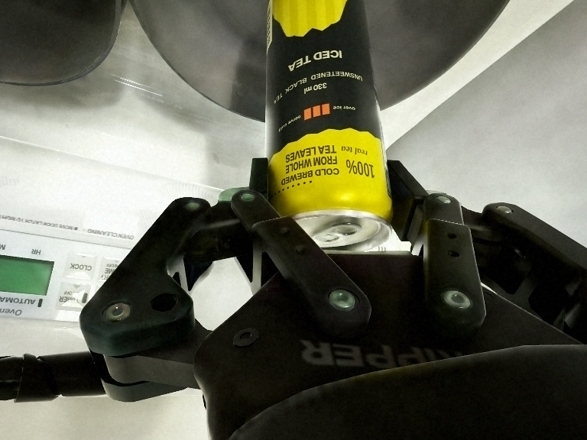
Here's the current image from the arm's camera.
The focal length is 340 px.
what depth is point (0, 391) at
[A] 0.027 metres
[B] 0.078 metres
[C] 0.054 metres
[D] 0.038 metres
B
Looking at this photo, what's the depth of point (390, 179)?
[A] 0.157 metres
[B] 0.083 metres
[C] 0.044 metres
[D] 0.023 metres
A
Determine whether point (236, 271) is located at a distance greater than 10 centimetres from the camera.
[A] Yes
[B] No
A
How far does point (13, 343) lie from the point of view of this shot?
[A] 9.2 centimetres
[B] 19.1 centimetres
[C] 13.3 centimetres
B
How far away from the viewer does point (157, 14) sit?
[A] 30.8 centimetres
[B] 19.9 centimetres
B
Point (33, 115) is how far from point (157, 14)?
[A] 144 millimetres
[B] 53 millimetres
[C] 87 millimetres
A
